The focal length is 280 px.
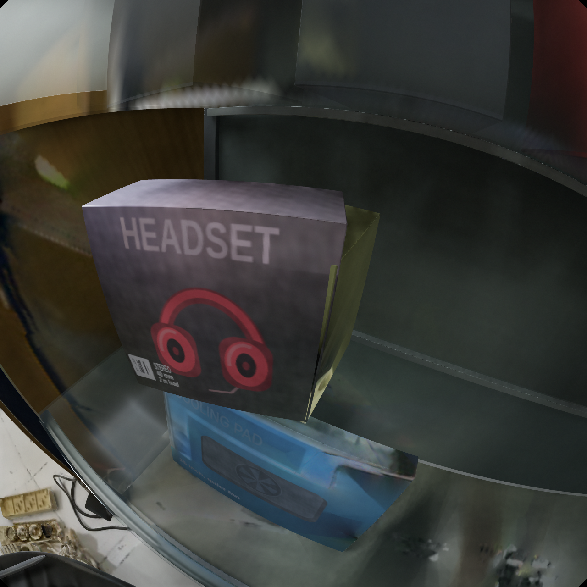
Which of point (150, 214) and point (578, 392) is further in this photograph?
point (578, 392)

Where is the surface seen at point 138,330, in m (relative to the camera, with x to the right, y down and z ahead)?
(-0.147, 0.035, 0.238)

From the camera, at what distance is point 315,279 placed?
0.18 metres

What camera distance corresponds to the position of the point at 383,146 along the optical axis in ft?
0.93

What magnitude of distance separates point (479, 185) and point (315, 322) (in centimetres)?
24.5

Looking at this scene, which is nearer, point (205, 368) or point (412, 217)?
point (205, 368)

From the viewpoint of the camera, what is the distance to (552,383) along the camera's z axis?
29.5 centimetres

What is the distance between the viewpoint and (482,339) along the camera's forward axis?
1.093 feet

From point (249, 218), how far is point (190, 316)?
100 millimetres

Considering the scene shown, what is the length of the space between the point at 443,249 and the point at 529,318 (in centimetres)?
16.0

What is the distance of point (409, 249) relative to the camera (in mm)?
331

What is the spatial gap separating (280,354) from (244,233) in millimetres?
104

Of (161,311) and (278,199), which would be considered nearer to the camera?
(278,199)

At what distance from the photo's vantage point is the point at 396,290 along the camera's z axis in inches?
14.38

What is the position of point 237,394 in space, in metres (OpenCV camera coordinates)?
(-0.056, 0.101, 0.266)

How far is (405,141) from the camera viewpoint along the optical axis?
27.0 centimetres

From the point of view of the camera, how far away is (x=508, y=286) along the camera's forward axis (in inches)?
11.21
